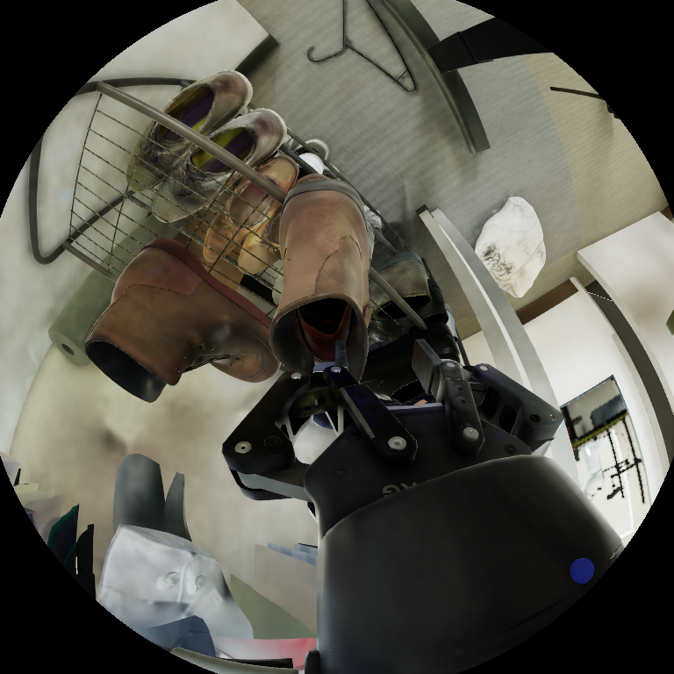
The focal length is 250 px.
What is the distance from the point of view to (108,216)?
33.4cm

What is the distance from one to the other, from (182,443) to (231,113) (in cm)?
67.3

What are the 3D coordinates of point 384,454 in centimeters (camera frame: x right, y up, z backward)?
(1.4, -3.5, -6.6)

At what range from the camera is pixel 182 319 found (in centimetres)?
23.8

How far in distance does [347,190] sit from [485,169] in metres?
0.748

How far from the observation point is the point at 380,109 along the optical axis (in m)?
0.477

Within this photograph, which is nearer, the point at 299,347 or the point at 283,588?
the point at 299,347

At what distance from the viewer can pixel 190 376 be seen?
566 mm

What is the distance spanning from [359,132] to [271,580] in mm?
1143

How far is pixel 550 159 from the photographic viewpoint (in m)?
0.481

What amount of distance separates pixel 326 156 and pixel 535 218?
77.0 cm

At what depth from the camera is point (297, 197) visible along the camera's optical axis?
7.94 inches

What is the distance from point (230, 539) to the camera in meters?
0.414

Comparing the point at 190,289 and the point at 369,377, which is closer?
the point at 190,289

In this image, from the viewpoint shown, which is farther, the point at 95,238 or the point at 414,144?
the point at 414,144

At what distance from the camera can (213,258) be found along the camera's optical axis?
46.0 cm

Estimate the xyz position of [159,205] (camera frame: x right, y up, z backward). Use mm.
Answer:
(-335, 247, -332)
